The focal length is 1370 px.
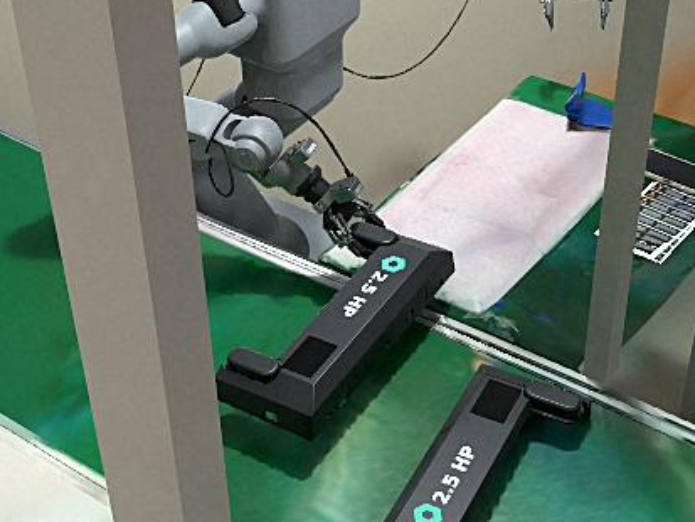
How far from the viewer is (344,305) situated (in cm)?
231.9

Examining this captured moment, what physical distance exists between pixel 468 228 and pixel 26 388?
0.899 m

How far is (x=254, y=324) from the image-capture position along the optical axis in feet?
8.181

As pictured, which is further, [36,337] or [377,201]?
[377,201]

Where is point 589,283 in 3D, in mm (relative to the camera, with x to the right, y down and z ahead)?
(446, 42, 2553)

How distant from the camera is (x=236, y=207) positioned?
329.9 centimetres

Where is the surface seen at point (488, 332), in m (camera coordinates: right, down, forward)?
(0.251, 0.128, 2.455)

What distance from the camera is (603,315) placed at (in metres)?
2.259

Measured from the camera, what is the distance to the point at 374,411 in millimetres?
2308

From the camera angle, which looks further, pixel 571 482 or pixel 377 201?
pixel 377 201

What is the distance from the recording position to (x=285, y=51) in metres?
2.760

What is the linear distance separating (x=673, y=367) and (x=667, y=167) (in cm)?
84.1

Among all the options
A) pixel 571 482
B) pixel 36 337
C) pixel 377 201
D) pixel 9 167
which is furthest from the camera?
pixel 377 201

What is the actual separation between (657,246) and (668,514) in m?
0.658

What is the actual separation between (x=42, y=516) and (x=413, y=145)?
7.904 feet

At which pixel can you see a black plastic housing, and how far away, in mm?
(377, 303), 2316 mm

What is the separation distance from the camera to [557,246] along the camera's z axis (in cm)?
264.2

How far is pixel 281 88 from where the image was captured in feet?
9.405
